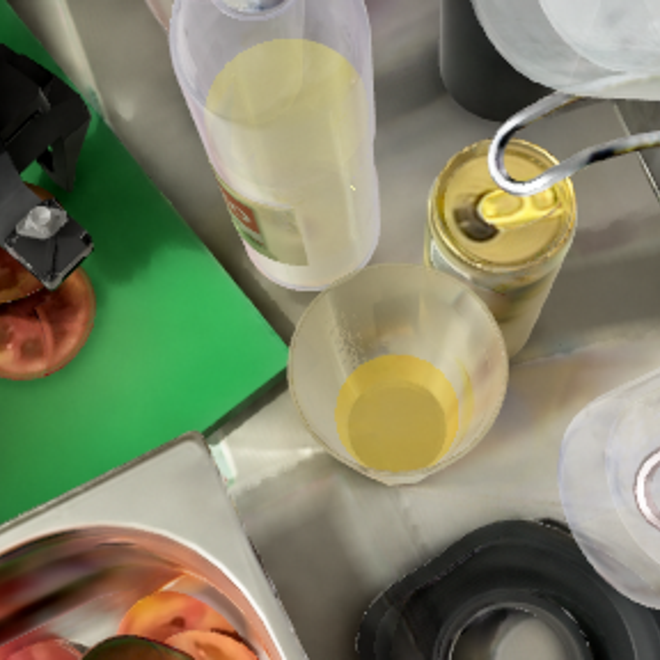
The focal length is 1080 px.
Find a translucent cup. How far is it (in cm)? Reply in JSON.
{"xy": [429, 397], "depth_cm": 50.1}
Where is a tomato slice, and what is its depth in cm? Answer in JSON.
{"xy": [175, 619], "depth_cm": 52.3}
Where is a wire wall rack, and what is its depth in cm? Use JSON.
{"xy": [583, 159], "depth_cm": 23.8}
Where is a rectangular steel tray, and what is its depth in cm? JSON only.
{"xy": [58, 594], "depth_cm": 52.0}
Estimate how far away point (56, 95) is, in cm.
48.6
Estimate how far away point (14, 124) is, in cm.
46.6
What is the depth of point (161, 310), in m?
0.555
